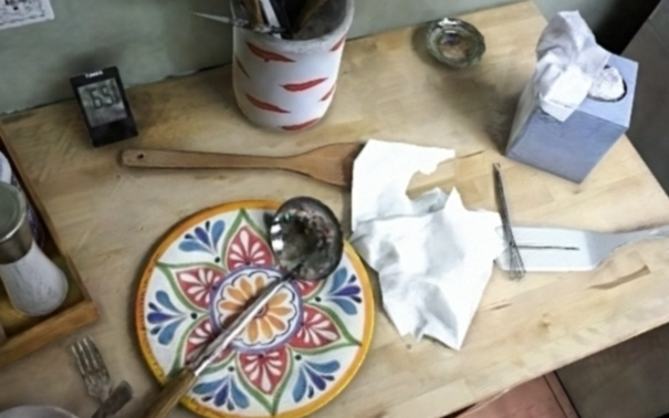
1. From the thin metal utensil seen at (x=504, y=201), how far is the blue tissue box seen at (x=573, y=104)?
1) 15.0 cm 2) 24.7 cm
1)
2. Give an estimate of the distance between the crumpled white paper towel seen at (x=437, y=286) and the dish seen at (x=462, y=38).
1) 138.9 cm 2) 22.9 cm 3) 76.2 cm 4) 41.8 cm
4)
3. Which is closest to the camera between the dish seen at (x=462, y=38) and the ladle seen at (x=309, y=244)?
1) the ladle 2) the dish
1)
